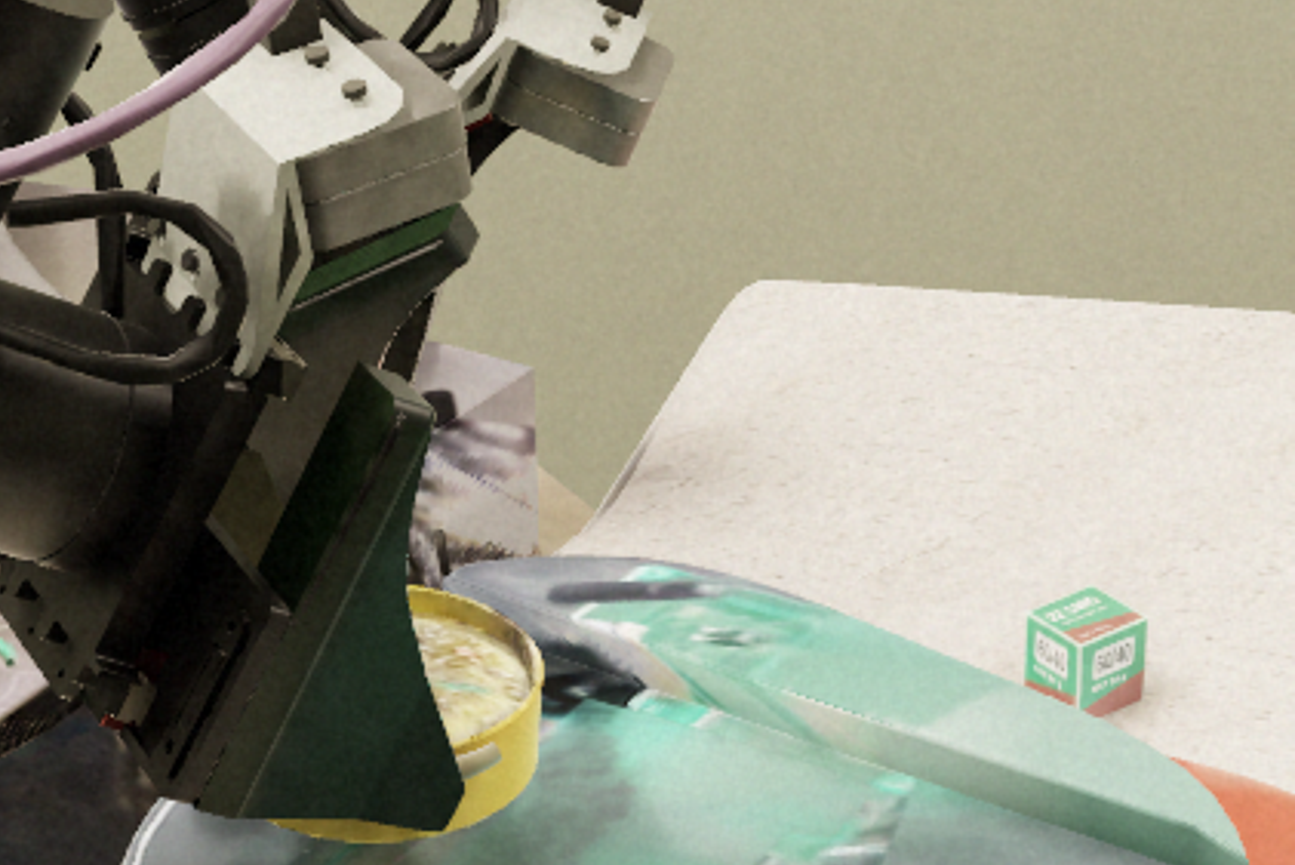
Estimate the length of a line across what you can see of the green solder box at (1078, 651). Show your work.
Real size ≈ 4.4 cm
Endpoints: (1024, 651), (1146, 651)
Apparent size = 1146 - 1024 = 122 px
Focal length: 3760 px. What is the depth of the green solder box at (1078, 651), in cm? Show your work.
Distance = focal length × real size / apparent size = 3760 × 4.4 / 122 = 135.6 cm
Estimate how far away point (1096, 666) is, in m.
1.377
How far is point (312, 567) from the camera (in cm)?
79.0
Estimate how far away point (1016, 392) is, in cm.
162.3
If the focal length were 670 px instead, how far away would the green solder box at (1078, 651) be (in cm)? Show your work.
Distance = focal length × real size / apparent size = 670 × 4.4 / 122 = 24.2 cm
